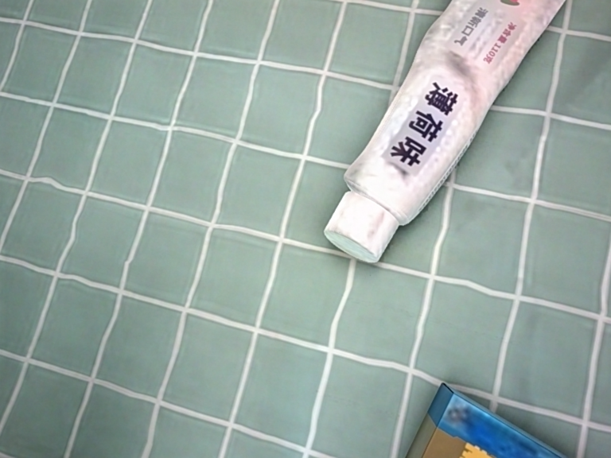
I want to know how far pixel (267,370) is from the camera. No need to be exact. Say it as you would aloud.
Twenty-two centimetres

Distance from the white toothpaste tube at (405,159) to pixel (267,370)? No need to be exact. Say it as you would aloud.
Twelve centimetres

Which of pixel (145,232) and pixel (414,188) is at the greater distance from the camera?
Pixel (145,232)

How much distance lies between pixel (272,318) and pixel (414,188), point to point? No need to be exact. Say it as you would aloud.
Ten centimetres

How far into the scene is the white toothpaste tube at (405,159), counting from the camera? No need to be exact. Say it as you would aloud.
Twenty centimetres

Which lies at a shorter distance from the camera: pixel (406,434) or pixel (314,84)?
Pixel (406,434)

